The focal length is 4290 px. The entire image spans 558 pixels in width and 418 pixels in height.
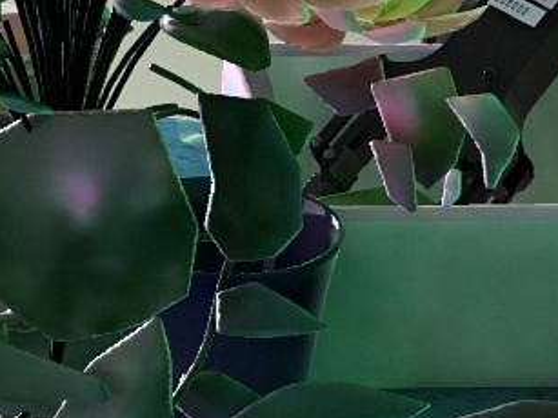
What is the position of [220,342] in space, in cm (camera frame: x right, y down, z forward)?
(-2.4, 5.4, 174.3)

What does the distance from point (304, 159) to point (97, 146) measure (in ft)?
2.141

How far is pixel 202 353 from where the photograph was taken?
147.0 centimetres

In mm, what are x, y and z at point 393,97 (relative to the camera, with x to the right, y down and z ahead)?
(36, -35, 1355)

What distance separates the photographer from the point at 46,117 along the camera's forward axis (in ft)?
4.387

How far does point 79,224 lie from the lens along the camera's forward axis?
1.351 m

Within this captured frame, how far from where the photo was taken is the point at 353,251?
1831mm

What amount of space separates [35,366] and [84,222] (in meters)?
0.049

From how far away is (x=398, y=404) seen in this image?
53.86 inches

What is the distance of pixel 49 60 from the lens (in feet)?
4.425

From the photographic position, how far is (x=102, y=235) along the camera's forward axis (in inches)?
53.29

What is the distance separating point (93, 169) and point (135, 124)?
0.022 m

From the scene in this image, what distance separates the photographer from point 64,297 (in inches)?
54.19

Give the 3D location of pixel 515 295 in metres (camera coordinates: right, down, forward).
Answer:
(0.102, 0.037, 1.852)

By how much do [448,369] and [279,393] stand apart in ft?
1.632

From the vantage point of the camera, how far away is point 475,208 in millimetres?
1832
